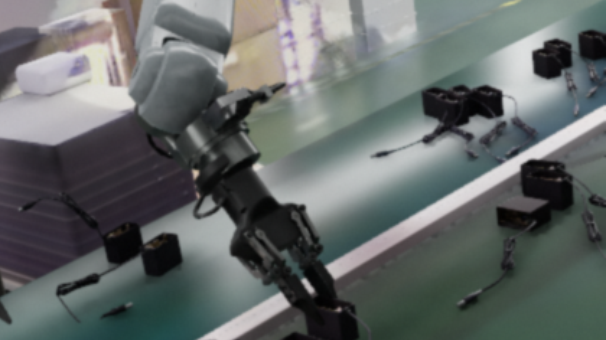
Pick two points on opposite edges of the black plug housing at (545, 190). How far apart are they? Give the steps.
Actual size ≈ 5.4 cm
Edge pixels: (527, 190), (572, 190)
Size in the image = 572 − 527 = 45 px
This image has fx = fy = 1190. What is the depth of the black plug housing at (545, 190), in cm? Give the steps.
Depth = focal length × actual size ÷ size in the image = 1190 × 5.4 ÷ 45 = 142.8 cm
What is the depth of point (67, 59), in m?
2.33
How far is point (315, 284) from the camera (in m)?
1.23
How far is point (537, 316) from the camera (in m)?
1.24
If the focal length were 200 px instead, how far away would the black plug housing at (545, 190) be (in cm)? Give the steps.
Depth = focal length × actual size ÷ size in the image = 200 × 5.4 ÷ 45 = 24.0 cm
